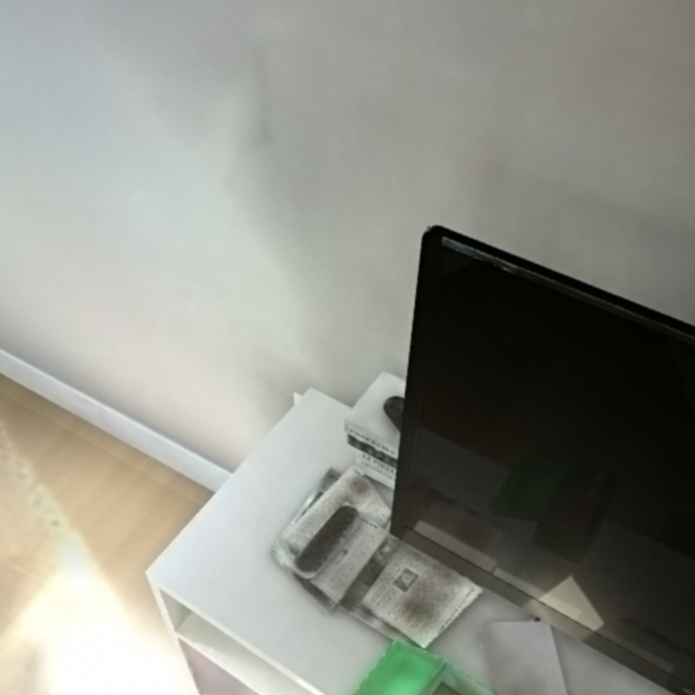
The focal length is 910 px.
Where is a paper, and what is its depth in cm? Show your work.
Pixel: (531, 662)
Edges: (495, 687), (561, 671)
Apparent size = √((561 - 495)² + (687 - 671)²) = 68 px
True size ≈ 9.3 cm
Distance from the camera = focal length · true size / apparent size = 910 · 9.3 / 68 = 124.5 cm
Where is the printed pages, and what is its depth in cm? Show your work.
Pixel: (424, 593)
Edges: (383, 571), (454, 619)
Apparent size = √((454 - 383)² + (619 - 571)²) = 86 px
True size ≈ 12.5 cm
Distance from the camera = focal length · true size / apparent size = 910 · 12.5 / 86 = 132.3 cm
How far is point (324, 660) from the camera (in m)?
1.317
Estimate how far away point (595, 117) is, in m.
0.948
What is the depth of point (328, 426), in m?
1.562
